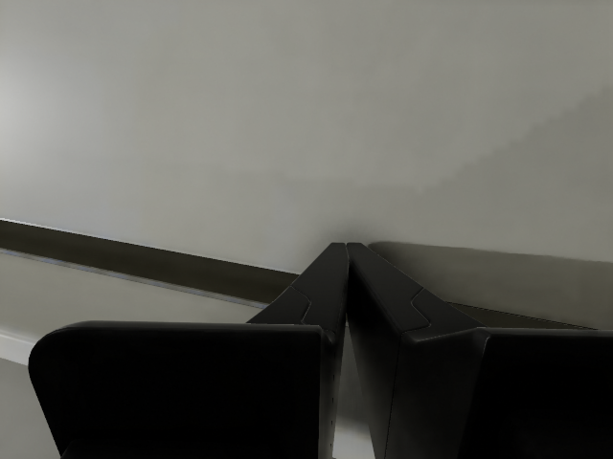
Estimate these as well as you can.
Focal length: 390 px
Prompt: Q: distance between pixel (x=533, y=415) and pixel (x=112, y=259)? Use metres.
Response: roughly 0.164 metres

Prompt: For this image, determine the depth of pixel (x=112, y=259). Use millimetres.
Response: roughly 164 millimetres

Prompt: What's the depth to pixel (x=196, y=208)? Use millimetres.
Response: roughly 123 millimetres

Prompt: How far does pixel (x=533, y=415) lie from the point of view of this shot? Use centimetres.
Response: roughly 3.8 centimetres

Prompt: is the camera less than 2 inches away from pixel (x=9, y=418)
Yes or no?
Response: no

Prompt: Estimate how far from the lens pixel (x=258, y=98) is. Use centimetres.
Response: roughly 10.8 centimetres

